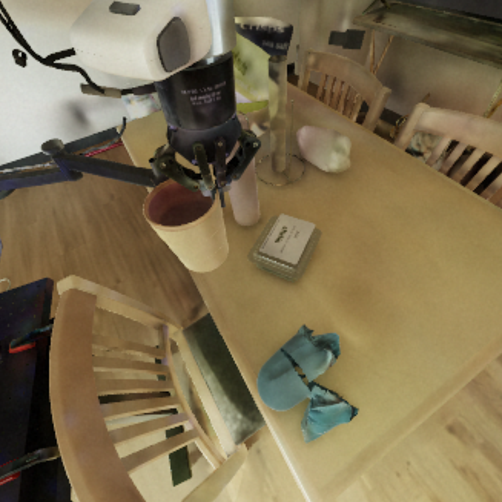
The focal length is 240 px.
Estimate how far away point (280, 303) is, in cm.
51.6
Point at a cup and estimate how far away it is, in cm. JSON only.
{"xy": [198, 231], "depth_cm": 31.5}
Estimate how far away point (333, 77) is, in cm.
94.2
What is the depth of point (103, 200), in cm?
185.0
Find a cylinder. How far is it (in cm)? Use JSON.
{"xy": [275, 114], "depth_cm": 58.7}
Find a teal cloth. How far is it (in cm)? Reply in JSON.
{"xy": [324, 416], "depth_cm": 34.1}
